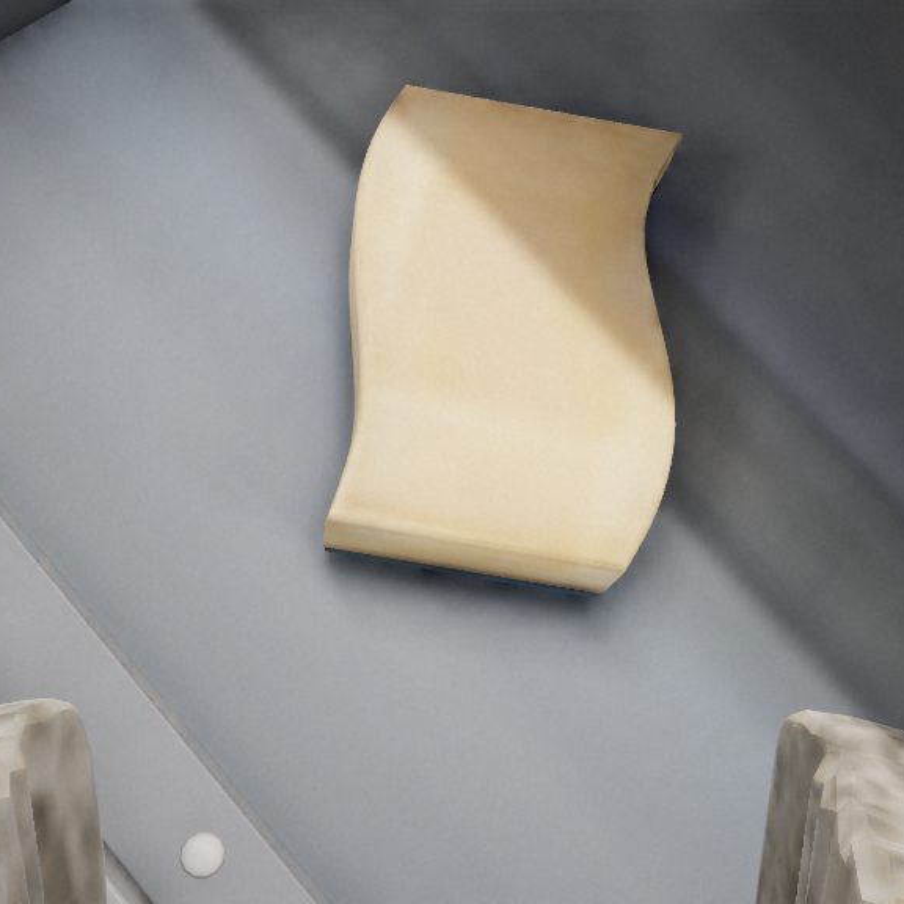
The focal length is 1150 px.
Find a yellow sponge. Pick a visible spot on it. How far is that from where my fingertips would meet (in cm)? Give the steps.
Where the fingertips would meet: pixel (432, 766), depth: about 11.9 cm
Yellow sponge: pixel (521, 298), depth: about 26.7 cm
Ahead = object depth - fingertip depth = 26.7 - 11.9 = 14.8 cm
Right of the fingertips: about 1.4 cm
Down from the fingertips: about -6.8 cm
Straight-line distance = sqrt(ahead^2 + right^2 + down^2) = sqrt(14.8^2 + 1.4^2 + (-6.8)^2) = 16.3 cm
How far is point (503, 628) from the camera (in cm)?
26.9
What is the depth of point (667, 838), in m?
0.258
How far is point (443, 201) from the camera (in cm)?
27.3
